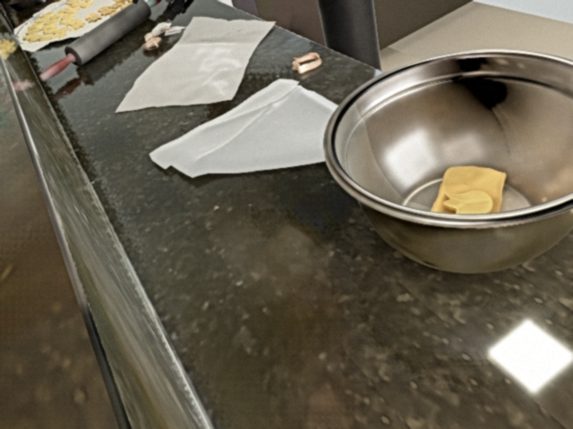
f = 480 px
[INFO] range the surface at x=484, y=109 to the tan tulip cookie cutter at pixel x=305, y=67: 15.1 inches
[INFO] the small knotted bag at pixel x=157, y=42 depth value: 42.5 inches
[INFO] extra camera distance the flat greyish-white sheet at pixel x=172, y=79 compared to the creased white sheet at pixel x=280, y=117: 8.6 inches
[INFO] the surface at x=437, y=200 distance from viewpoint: 20.1 inches
